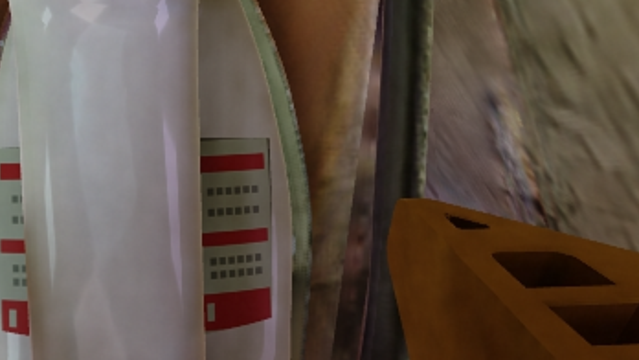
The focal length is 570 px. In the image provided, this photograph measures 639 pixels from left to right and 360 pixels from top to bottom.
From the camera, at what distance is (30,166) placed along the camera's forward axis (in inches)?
3.39

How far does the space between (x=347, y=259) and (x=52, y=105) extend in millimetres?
154

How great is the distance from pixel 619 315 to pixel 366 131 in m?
0.15

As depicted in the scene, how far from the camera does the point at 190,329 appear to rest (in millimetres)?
97

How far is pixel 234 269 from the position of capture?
15.0 centimetres

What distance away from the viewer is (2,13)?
0.577ft

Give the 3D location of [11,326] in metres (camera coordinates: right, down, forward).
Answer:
(-0.078, 0.038, 0.139)

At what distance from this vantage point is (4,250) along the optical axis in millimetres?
137

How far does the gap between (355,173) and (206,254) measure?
0.265 feet

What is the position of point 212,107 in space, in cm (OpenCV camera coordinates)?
(-2.8, -1.9, 14.7)

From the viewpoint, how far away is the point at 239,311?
0.15 metres

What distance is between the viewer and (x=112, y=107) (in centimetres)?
8.6

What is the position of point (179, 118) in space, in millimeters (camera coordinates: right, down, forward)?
(-23, -10, 91)

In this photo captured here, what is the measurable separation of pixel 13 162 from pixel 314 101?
10.7cm

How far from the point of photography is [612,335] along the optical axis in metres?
0.08

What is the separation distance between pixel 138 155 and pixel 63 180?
13 mm

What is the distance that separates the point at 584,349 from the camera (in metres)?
0.07

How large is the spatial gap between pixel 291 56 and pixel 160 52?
0.392 ft
